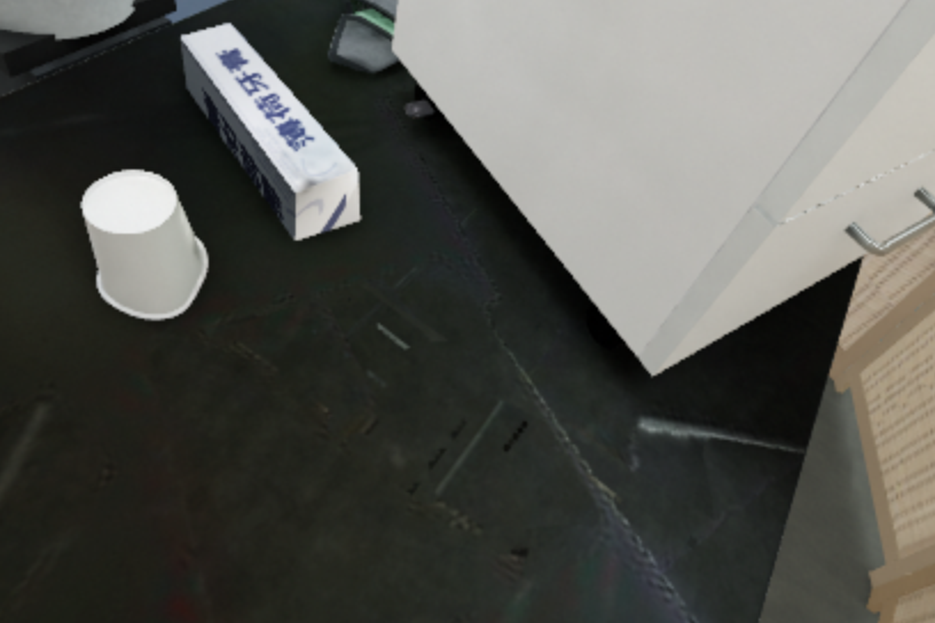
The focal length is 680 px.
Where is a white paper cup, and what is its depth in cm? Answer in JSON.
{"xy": [152, 223], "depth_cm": 43.4}
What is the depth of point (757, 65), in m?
0.335
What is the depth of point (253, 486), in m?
0.409
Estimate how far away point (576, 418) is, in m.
0.490
